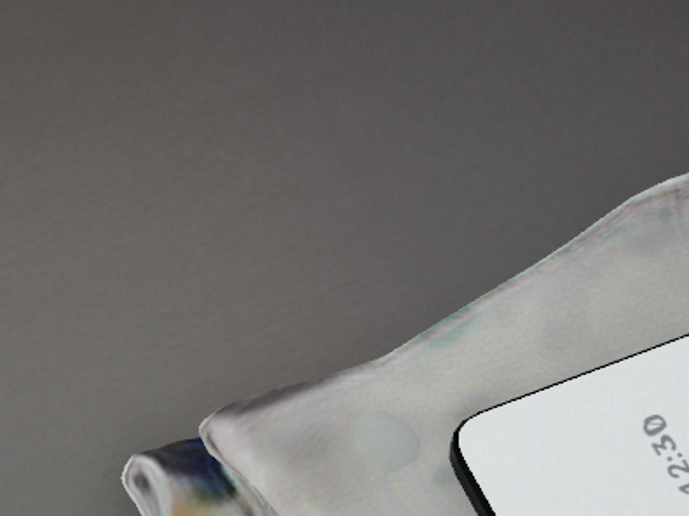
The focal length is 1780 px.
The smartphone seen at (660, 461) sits 457 mm from the camera.
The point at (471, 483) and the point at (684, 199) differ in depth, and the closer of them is the point at (471, 483).
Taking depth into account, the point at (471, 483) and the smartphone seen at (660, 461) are 49 mm apart.
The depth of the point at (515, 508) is 445 mm.
